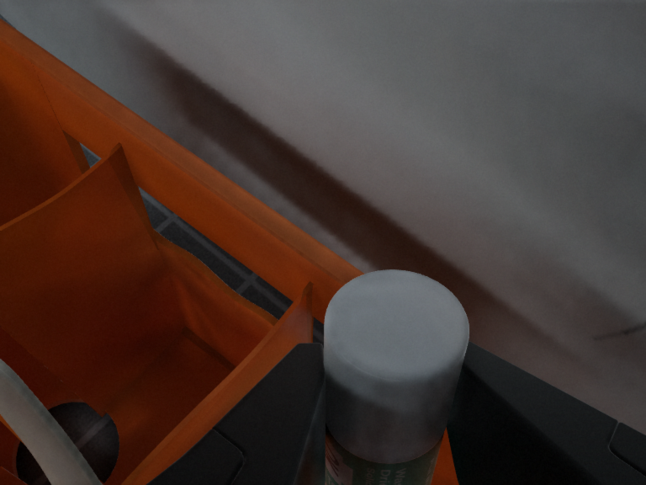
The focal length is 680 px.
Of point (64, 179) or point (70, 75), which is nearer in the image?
point (70, 75)

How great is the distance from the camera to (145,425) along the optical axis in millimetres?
248

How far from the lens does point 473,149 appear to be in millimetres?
143

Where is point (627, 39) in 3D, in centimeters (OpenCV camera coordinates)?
(4.5, -3.0, 10.0)

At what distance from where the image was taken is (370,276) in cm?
9.6

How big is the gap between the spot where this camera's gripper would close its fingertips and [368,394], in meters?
0.023

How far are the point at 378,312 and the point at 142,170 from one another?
101mm

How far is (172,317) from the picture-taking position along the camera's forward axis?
0.830 feet

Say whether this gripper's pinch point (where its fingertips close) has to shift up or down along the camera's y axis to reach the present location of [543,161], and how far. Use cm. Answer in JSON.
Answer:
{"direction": "up", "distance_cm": 3.7}

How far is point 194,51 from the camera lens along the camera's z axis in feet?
0.700

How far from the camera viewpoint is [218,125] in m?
0.237

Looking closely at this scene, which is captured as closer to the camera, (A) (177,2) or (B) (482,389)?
(B) (482,389)

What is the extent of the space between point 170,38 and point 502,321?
0.448 ft

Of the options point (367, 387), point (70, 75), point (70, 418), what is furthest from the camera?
point (70, 418)

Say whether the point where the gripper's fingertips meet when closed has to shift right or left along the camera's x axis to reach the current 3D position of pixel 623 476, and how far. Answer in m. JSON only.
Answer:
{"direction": "right", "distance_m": 0.020}

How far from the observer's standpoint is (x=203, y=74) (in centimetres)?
22.0

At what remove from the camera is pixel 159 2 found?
210mm

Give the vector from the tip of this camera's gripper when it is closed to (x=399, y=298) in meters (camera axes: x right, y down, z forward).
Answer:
(0.002, -0.014, -0.017)

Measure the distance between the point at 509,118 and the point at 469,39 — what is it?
0.055 feet

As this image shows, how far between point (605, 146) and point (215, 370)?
181 mm

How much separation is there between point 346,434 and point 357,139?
0.311ft

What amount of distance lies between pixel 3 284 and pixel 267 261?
0.065 metres

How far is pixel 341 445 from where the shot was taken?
100mm

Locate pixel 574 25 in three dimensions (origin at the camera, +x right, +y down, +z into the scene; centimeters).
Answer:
(3.9, -3.4, 10.6)

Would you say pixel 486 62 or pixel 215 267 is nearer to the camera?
pixel 486 62

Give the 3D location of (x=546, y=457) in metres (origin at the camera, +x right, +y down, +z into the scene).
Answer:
(0.023, 0.022, 0.071)

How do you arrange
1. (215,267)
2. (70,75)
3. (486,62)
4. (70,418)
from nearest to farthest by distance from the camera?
1. (486,62)
2. (70,75)
3. (70,418)
4. (215,267)
